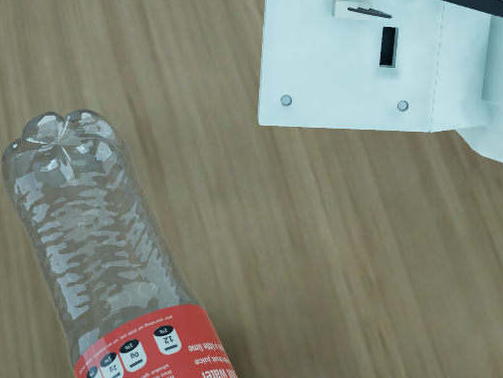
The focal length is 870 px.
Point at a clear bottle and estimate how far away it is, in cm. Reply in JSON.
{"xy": [99, 266], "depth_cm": 38.2}
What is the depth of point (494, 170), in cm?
42.4
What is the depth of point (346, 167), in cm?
44.3
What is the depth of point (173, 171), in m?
0.47
